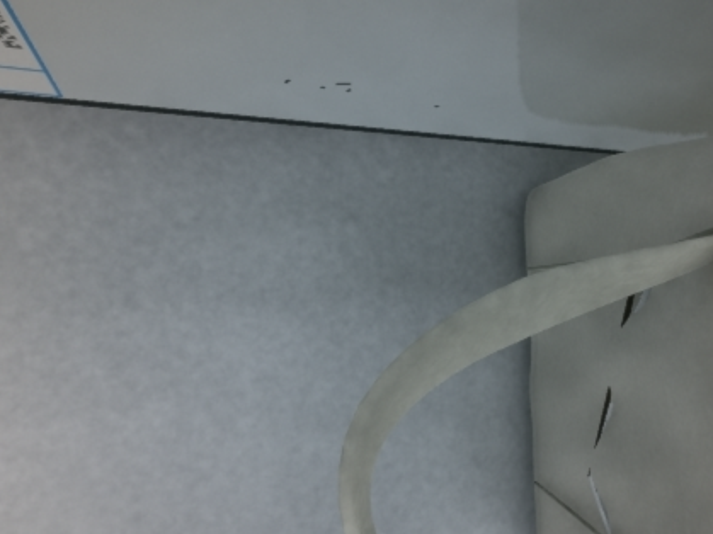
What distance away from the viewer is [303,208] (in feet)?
0.93

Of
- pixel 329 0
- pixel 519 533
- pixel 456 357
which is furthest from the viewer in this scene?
pixel 519 533

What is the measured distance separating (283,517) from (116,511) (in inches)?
3.03

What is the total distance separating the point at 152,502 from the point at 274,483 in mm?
56

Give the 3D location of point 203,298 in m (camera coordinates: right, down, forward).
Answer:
(-0.074, 0.016, 0.266)

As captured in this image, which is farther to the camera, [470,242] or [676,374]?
[470,242]

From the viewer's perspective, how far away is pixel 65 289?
249mm

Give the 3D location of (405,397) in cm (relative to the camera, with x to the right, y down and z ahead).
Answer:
(1.2, 3.1, 12.5)

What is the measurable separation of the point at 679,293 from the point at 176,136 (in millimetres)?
230

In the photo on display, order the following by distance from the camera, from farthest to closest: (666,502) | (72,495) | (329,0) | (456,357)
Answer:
(72,495) > (666,502) > (329,0) > (456,357)

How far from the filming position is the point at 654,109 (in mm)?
252

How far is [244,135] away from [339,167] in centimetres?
5.1

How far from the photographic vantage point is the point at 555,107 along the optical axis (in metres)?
0.25

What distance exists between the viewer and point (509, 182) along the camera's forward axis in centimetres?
32.3

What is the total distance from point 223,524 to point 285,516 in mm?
30

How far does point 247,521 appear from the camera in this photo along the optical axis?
0.26 meters

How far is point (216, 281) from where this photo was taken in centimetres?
26.8

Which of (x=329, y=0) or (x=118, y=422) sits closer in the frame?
(x=329, y=0)

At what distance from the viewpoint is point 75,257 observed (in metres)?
0.25

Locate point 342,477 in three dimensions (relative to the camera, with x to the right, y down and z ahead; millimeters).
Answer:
(-3, 46, 115)

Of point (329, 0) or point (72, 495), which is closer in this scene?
point (329, 0)

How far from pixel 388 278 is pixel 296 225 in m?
0.06

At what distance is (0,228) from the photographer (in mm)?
243
